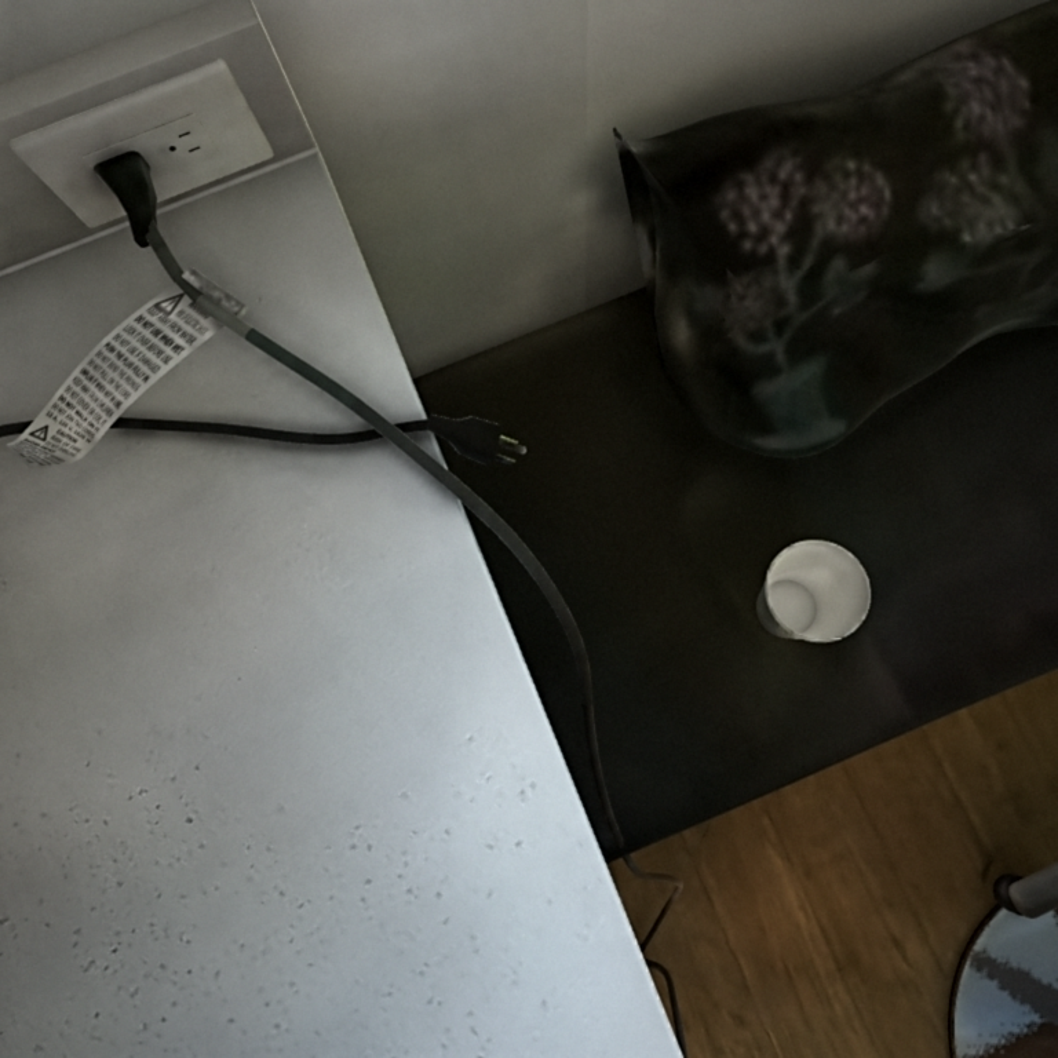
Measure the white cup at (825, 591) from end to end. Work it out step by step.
Real size ≈ 9.0 cm
Edges: (764, 583), (870, 598)
Size in pixels = √((870 − 764)² + (598 − 583)²) = 107 px
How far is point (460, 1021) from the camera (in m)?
0.42
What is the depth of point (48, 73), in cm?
44.0
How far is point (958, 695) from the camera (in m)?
0.81
